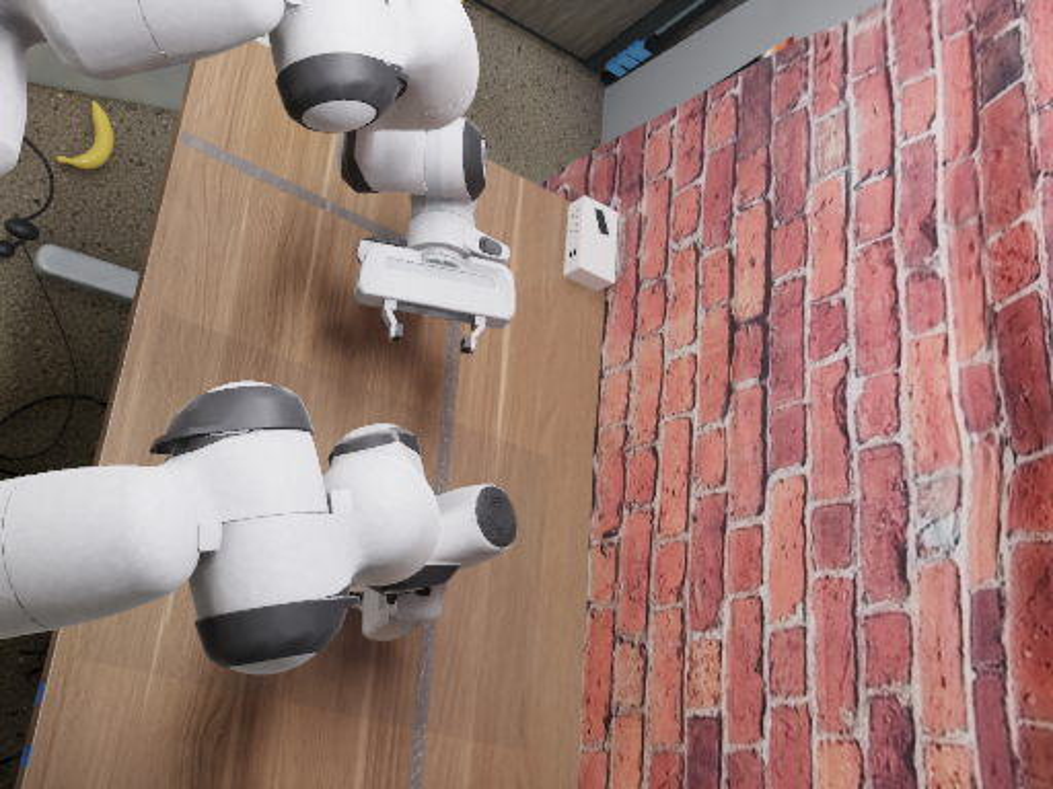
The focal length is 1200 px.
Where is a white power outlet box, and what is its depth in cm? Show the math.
Pixel: (583, 249)
Endpoints: (588, 287), (594, 201)
Apparent size = sqrt((594 - 588)^2 + (287 - 201)^2) = 86 px
True size: about 14.5 cm
Depth = focal length * true size / apparent size = 1200 * 14.5 / 86 = 202.3 cm
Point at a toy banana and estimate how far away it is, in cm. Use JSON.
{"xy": [103, 146], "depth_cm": 250.2}
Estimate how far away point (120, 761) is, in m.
1.31
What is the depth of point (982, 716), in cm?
124.8
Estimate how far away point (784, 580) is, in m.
1.50
